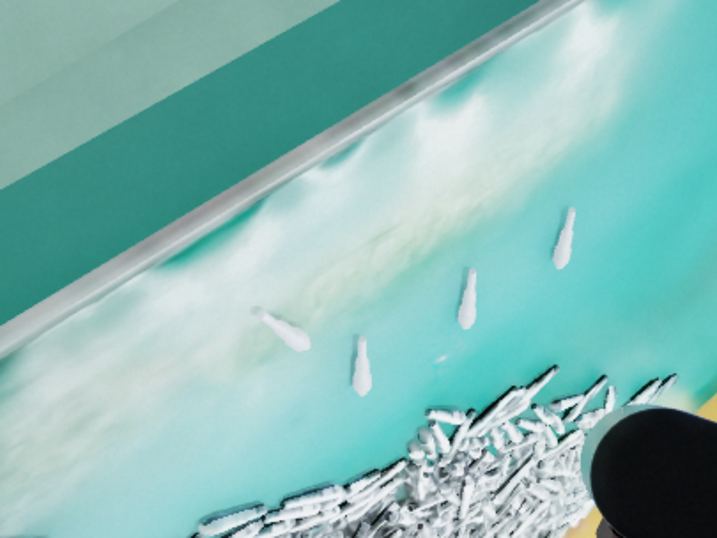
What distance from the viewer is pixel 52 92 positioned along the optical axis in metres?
0.362

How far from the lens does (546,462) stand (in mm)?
478

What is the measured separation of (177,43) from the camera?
375 mm

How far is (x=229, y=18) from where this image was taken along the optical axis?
38.1 cm

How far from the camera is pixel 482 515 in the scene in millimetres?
456

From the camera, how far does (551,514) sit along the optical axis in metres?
0.510

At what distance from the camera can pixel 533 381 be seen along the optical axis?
15.98 inches

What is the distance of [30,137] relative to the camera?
354 millimetres
